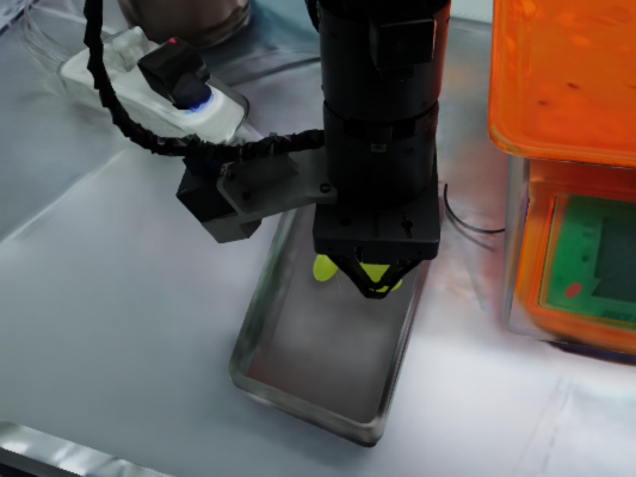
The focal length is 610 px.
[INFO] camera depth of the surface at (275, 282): 16.9 in
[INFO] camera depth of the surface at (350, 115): 11.0 in
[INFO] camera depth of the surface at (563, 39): 17.1 in
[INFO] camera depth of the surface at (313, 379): 15.5 in
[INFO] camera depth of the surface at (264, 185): 13.8 in
